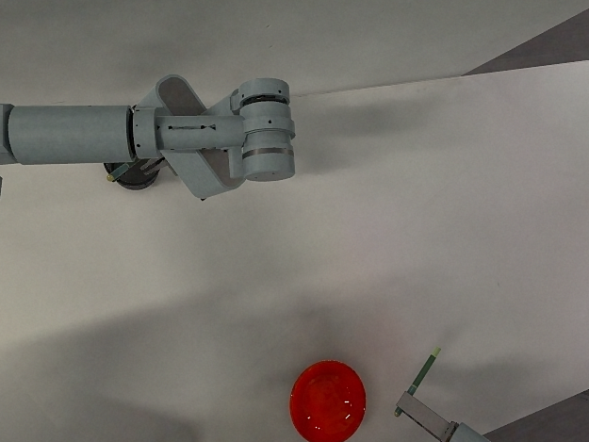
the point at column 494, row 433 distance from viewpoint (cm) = 194
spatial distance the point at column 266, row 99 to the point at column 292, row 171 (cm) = 7
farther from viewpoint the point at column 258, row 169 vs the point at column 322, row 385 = point at column 322, row 385
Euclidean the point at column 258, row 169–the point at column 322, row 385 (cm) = 61
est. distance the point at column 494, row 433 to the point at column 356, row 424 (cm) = 141
